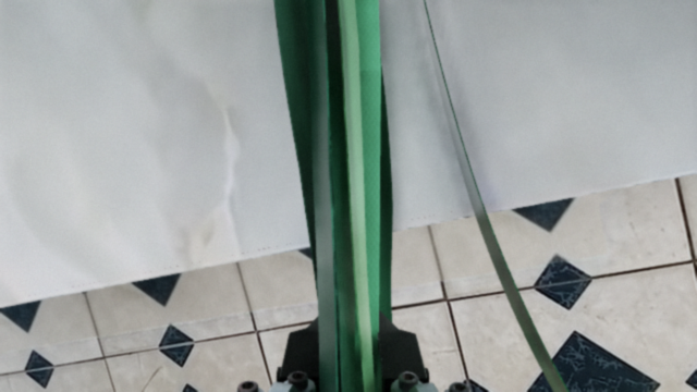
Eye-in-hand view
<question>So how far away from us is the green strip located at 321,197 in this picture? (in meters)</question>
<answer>Somewhere near 0.137 meters.</answer>
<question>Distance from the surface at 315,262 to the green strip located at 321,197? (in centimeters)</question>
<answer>About 2.0 centimeters.</answer>
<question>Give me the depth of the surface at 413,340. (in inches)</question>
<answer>The depth is 6.4 inches.</answer>
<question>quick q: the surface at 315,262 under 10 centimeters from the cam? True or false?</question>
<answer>False.</answer>
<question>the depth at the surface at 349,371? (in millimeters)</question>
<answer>Estimated at 137 millimeters.</answer>
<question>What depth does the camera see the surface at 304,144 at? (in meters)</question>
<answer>0.149 meters from the camera.</answer>
